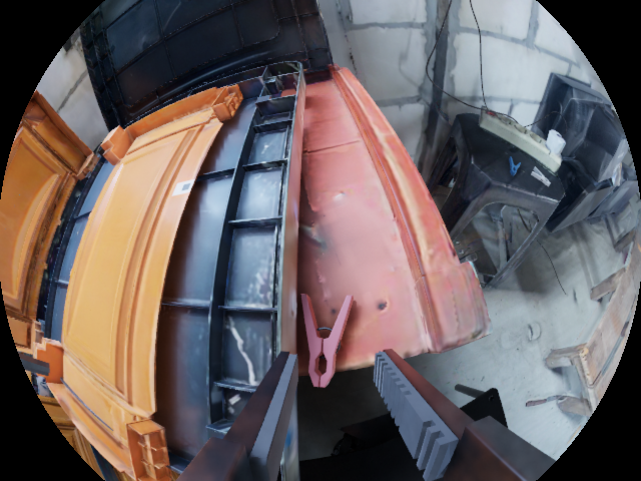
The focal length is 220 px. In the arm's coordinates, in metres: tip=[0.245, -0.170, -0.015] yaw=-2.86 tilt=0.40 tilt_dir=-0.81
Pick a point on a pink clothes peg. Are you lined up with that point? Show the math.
Pink clothes peg: pixel (314, 337)
Going straight down, the gripper lands at: (346, 361)
Error right in the picture ≈ -0.016 m
Error up in the picture ≈ 0.014 m
Picture right, in the arm's axes = (cos(yaw), sin(yaw)) = (cos(-2.86), sin(-2.86)) = (-0.961, -0.278)
Picture up, in the arm's axes = (-sin(yaw), cos(yaw)) = (0.278, -0.961)
Move = error right × picture right + error up × picture up = -0.016 × (-0.961, -0.278) + 0.014 × (0.278, -0.961) = (0.019, -0.009) m
Goal = tip + move = (0.245, -0.170) + (0.019, -0.009) = (0.264, -0.179) m
Length of the move = √(0.019² + (-0.009)²) = 0.021 m
Lined up (within 0.02 m)? 0.021 ≥ 0.02, so no
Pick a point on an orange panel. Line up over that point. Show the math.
Orange panel: pixel (182, 134)
Going straight down, the gripper lands at: (346, 361)
Error right in the picture ≈ -0.161 m
Error up in the picture ≈ 0.202 m
Picture right, in the arm's axes = (cos(yaw), sin(yaw)) = (cos(-2.86), sin(-2.86)) = (-0.961, -0.278)
Picture up, in the arm's axes = (-sin(yaw), cos(yaw)) = (0.278, -0.961)
Move = error right × picture right + error up × picture up = -0.161 × (-0.961, -0.278) + 0.202 × (0.278, -0.961) = (0.211, -0.149) m
Goal = tip + move = (0.245, -0.170) + (0.211, -0.149) = (0.456, -0.319) m
Length of the move = √(0.211² + (-0.149)²) = 0.258 m
Lined up to begin with (within 0.02 m)? 0.258 ≥ 0.02, so no
